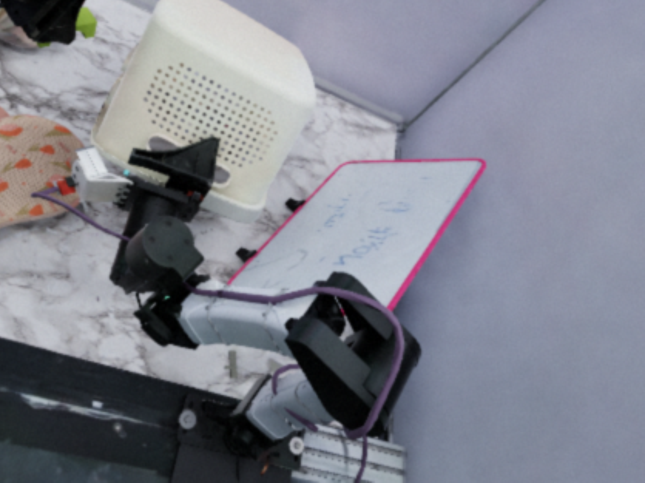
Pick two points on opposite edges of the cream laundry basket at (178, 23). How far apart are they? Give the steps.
True size ≈ 24.3 cm
Opposite edges: (125, 60), (292, 145)
Size in the image = sqrt((292 - 125)^2 + (145 - 60)^2) = 187 px
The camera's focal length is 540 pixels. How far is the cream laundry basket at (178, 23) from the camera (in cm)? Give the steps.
Distance = focal length * true size / size in the image = 540 * 24.3 / 187 = 70.2 cm
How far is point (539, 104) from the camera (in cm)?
92.5
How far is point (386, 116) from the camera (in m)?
1.31
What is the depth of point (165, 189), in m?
0.65
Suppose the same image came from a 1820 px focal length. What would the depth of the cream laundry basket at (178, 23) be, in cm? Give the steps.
Distance = focal length * true size / size in the image = 1820 * 24.3 / 187 = 236.5 cm
